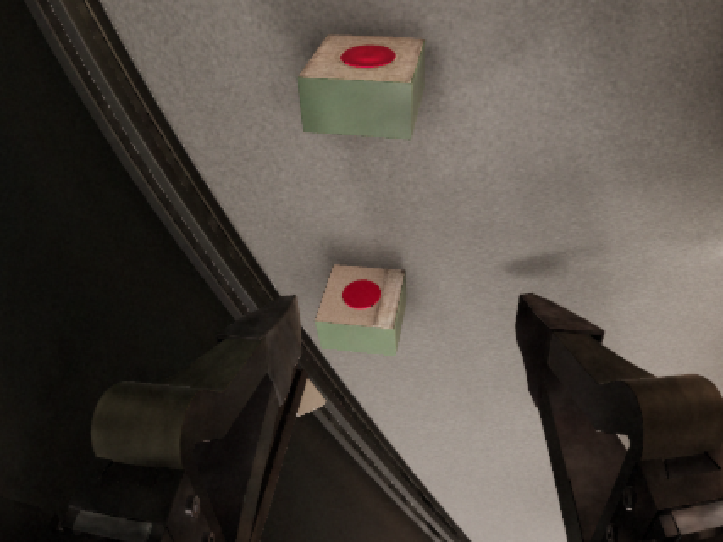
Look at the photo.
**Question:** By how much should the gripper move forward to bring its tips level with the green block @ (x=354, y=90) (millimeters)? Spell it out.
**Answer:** Thirty millimetres

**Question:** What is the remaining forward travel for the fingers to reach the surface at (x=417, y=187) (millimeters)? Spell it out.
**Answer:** Eighty-two millimetres

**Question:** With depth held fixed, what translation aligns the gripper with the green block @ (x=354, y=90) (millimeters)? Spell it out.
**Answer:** Seventeen millimetres to the left and fifty-nine millimetres up

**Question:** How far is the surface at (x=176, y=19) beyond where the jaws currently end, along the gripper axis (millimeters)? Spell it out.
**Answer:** Seventy-four millimetres

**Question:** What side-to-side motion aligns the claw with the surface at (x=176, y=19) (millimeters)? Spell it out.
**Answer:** Ninety-two millimetres to the left

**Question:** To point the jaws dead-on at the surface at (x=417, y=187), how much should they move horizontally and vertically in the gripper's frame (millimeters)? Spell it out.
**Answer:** Four millimetres to the right and nine millimetres up

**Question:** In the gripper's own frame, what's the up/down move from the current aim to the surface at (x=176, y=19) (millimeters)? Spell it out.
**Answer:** Eighty-three millimetres up

